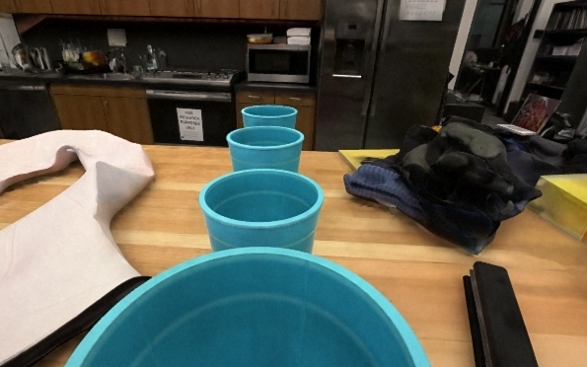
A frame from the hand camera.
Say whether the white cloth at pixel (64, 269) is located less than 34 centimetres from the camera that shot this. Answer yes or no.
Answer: yes
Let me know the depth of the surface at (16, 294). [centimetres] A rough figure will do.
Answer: About 23 centimetres from the camera.
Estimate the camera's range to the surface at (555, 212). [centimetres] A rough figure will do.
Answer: Maybe 38 centimetres.
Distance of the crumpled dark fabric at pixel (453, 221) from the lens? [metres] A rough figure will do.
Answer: The depth is 0.31 metres.
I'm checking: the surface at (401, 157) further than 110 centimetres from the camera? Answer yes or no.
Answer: no
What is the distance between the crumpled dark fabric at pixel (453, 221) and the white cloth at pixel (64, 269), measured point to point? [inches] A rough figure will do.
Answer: Estimated: 14 inches.
